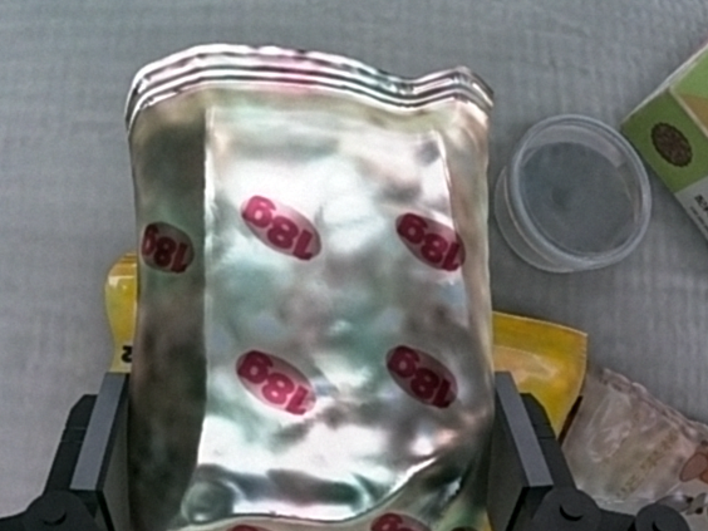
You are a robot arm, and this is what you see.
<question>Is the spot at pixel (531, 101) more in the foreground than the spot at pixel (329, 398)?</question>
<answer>no</answer>
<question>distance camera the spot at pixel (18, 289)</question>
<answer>25.5 cm</answer>
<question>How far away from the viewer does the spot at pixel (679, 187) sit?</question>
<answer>28.0 cm</answer>
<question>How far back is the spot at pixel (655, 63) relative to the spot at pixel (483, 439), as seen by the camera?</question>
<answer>17.2 cm</answer>
